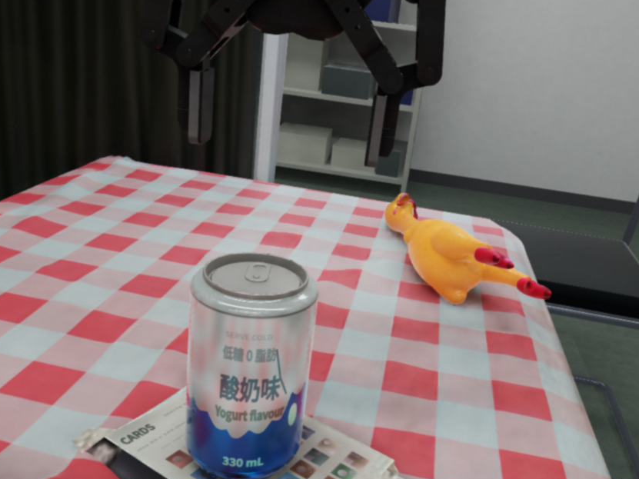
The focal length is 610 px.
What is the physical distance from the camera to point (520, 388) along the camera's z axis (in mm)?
453

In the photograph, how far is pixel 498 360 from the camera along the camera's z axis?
488 millimetres

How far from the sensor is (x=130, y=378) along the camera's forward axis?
0.429 m

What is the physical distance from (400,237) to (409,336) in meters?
0.254

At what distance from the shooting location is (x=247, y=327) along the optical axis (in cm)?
28.9

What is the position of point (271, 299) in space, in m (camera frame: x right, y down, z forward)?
(-0.023, 0.029, 0.292)

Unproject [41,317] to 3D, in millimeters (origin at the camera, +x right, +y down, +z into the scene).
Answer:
(-220, 62, 495)

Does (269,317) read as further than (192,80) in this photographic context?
No

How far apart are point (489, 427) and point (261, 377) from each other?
18.9 centimetres

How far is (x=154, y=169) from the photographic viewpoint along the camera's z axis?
0.926 m

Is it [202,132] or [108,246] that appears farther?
[108,246]

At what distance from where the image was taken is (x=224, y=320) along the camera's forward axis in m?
0.290

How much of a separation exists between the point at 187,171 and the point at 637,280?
106.7 centimetres

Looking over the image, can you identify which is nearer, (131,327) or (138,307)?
(131,327)

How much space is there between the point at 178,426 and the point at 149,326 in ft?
0.459

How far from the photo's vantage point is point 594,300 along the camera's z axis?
4.297 ft

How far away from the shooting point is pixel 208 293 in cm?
29.6

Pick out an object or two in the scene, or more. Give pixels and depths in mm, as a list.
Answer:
- orange rubber chicken (471, 265): 567 mm
